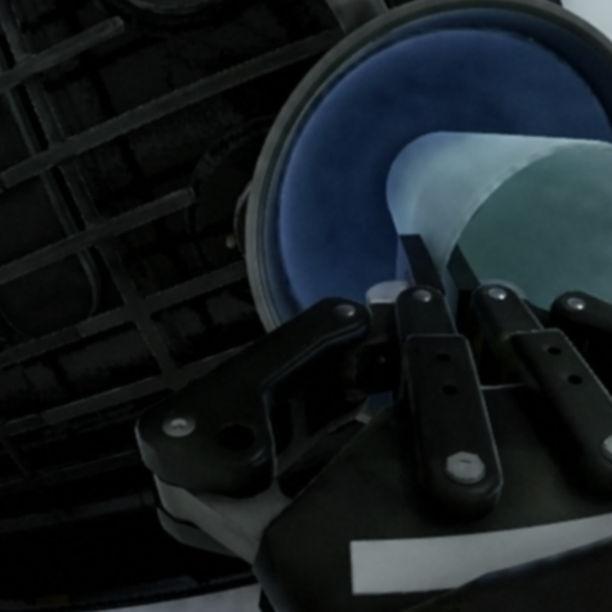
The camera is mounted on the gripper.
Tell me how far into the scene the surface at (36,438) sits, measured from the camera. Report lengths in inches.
16.1 inches
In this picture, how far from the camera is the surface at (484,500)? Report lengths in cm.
7.0 centimetres
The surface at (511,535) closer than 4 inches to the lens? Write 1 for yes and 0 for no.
1
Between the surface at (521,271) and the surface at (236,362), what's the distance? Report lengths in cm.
16.5 centimetres
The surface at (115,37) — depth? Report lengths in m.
0.303 metres
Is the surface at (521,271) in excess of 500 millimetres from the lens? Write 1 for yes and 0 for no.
0
